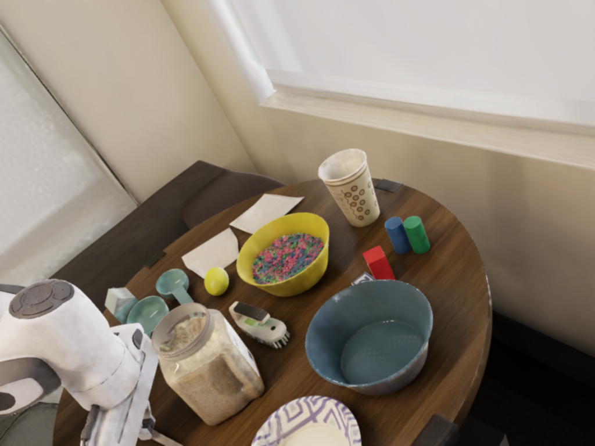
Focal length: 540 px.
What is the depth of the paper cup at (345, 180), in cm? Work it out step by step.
Actual span ≈ 14.2 cm
Opposite edges: (339, 151), (357, 227)
Apparent span = √((357 − 339)² + (227 − 151)²) = 78 px
Distance = focal length × actual span ÷ apparent span = 540 × 14.2 ÷ 78 = 98.3 cm
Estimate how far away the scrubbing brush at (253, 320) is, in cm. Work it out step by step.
Actual span ≈ 10.4 cm
Opposite edges: (230, 306), (284, 341)
Apparent span = √((284 − 230)² + (341 − 306)²) = 64 px
Distance = focal length × actual span ÷ apparent span = 540 × 10.4 ÷ 64 = 87.8 cm
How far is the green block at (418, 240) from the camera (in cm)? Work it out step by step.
Actual span ≈ 6.4 cm
Opposite edges: (410, 217), (423, 253)
Apparent span = √((423 − 410)² + (253 − 217)²) = 38 px
Distance = focal length × actual span ÷ apparent span = 540 × 6.4 ÷ 38 = 90.9 cm
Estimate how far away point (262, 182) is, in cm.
187.3
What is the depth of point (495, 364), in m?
1.85
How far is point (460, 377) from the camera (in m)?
0.68
